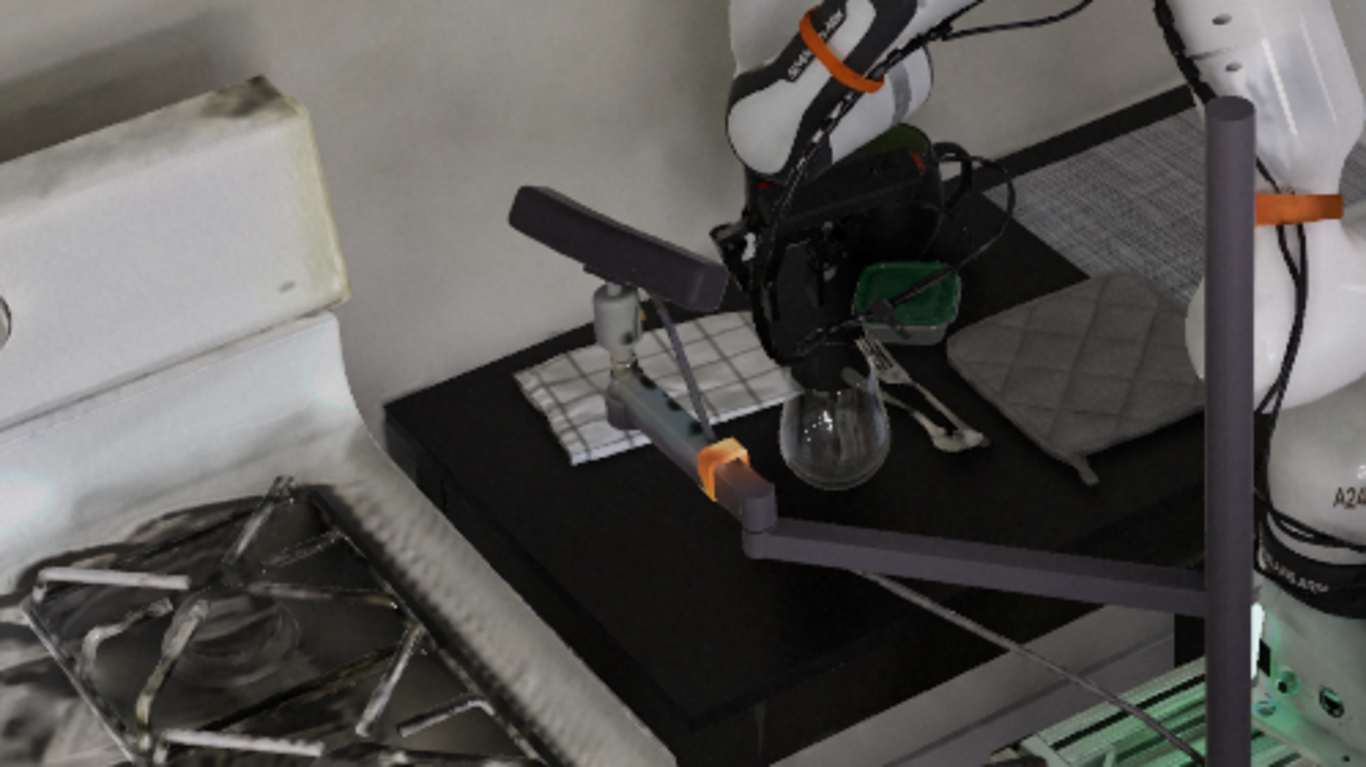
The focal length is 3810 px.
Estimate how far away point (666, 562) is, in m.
3.04
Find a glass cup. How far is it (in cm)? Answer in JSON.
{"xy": [847, 436], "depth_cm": 305.8}
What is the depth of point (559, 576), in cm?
302.7
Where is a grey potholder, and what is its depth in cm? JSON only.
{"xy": [1041, 373], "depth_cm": 321.9}
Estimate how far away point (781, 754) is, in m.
2.96
